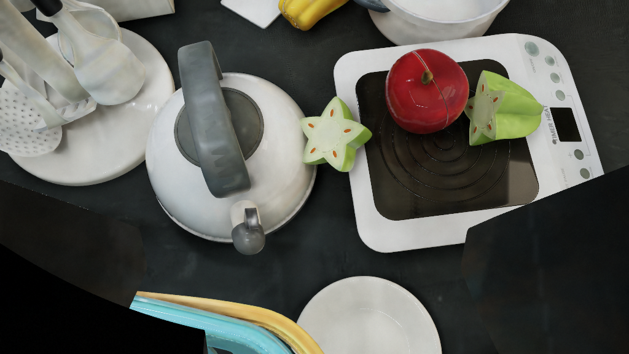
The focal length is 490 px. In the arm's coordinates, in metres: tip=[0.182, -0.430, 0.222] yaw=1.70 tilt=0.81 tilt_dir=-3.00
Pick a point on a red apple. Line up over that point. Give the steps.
Red apple: at (449, 78)
Spot straight below the gripper: (315, 307)
Gap right in the image: about 0.084 m
Gap up in the image: about 0.131 m
Image right, in the arm's axes = (cos(yaw), sin(yaw)) = (cos(1.70), sin(1.70)) = (-0.129, 0.992)
Image up, in the arm's axes = (-sin(yaw), cos(yaw)) = (-0.992, -0.129)
Move = gap right * image right + gap up * image up = 0.084 * (-0.129, 0.992) + 0.131 * (-0.992, -0.129) = (-0.141, 0.066) m
Goal = tip + move = (0.182, -0.430) + (-0.141, 0.066) = (0.041, -0.364) m
Distance to move = sqrt((-0.141)^2 + 0.066^2) = 0.156 m
Lined up before the move (within 0.02 m)? 0.156 >= 0.02, so no
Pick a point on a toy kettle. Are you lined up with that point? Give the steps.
Toy kettle: at (233, 203)
Spot straight below the gripper: (315, 307)
Gap right in the image: about -0.052 m
Gap up in the image: about 0.061 m
Image right, in the arm's axes = (cos(yaw), sin(yaw)) = (cos(1.70), sin(1.70)) = (-0.129, 0.992)
Image up, in the arm's axes = (-sin(yaw), cos(yaw)) = (-0.992, -0.129)
Move = gap right * image right + gap up * image up = -0.052 * (-0.129, 0.992) + 0.061 * (-0.992, -0.129) = (-0.054, -0.059) m
Goal = tip + move = (0.182, -0.430) + (-0.054, -0.059) = (0.128, -0.489) m
Distance to move = sqrt((-0.054)^2 + (-0.059)^2) = 0.080 m
Lined up (within 0.02 m)? 0.080 >= 0.02, so no
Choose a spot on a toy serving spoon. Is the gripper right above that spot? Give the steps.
Toy serving spoon: at (112, 82)
Spot straight below the gripper: (315, 307)
Gap right in the image: about -0.144 m
Gap up in the image: about 0.155 m
Image right, in the arm's axes = (cos(yaw), sin(yaw)) = (cos(1.70), sin(1.70)) = (-0.129, 0.992)
Image up, in the arm's axes = (-sin(yaw), cos(yaw)) = (-0.992, -0.129)
Move = gap right * image right + gap up * image up = -0.144 * (-0.129, 0.992) + 0.155 * (-0.992, -0.129) = (-0.135, -0.163) m
Goal = tip + move = (0.182, -0.430) + (-0.135, -0.163) = (0.047, -0.593) m
Distance to move = sqrt((-0.135)^2 + (-0.163)^2) = 0.212 m
Lined up (within 0.02 m)? 0.212 >= 0.02, so no
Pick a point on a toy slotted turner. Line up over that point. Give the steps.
Toy slotted turner: at (53, 116)
Spot straight below the gripper: (315, 307)
Gap right in the image: about -0.168 m
Gap up in the image: about 0.116 m
Image right, in the arm's axes = (cos(yaw), sin(yaw)) = (cos(1.70), sin(1.70)) = (-0.129, 0.992)
Image up, in the arm's axes = (-sin(yaw), cos(yaw)) = (-0.992, -0.129)
Move = gap right * image right + gap up * image up = -0.168 * (-0.129, 0.992) + 0.116 * (-0.992, -0.129) = (-0.093, -0.182) m
Goal = tip + move = (0.182, -0.430) + (-0.093, -0.182) = (0.089, -0.612) m
Distance to move = sqrt((-0.093)^2 + (-0.182)^2) = 0.204 m
Lined up before the move (within 0.02 m)? 0.204 >= 0.02, so no
